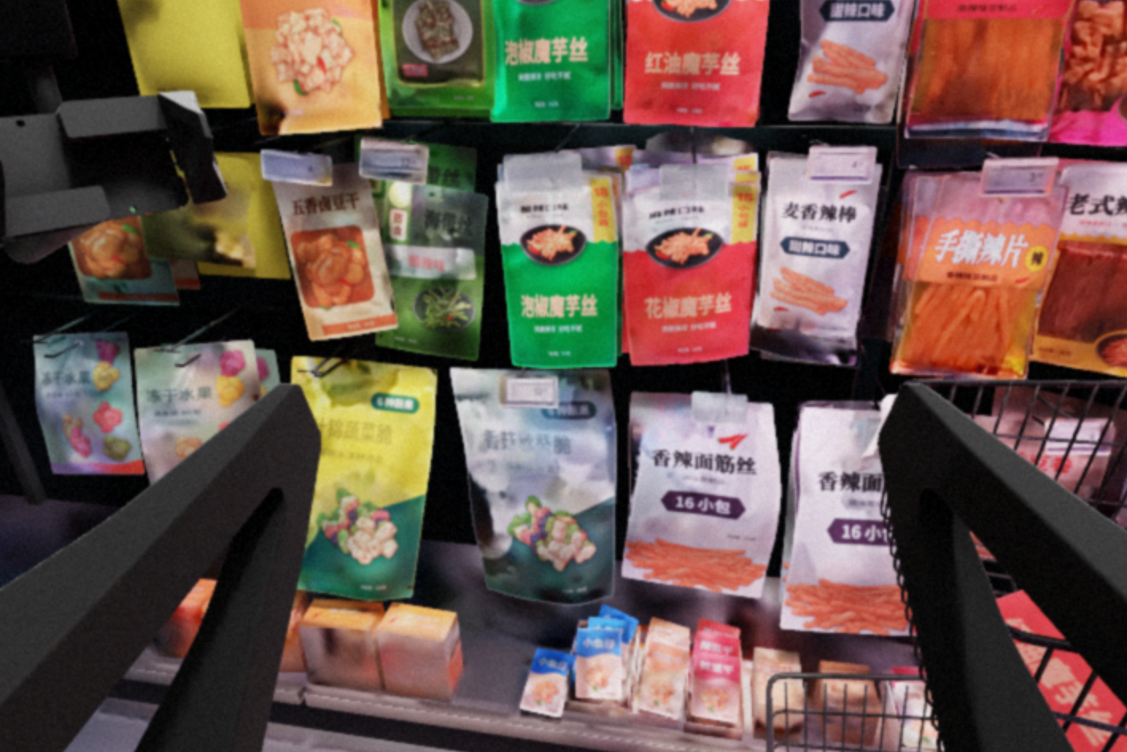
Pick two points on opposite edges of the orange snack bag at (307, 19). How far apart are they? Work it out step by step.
Real span ≈ 16.9 cm
Edges: (243, 26), (371, 13)
Apparent span = √((371 − 243)² + (26 − 13)²) = 129 px
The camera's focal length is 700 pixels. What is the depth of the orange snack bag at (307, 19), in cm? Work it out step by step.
Depth = focal length × real span ÷ apparent span = 700 × 16.9 ÷ 129 = 91.7 cm
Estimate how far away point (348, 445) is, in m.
1.169
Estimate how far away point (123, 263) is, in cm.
111.4
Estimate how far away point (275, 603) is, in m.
0.097
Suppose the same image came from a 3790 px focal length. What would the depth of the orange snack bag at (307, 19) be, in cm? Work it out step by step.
Depth = focal length × real span ÷ apparent span = 3790 × 16.9 ÷ 129 = 496.5 cm
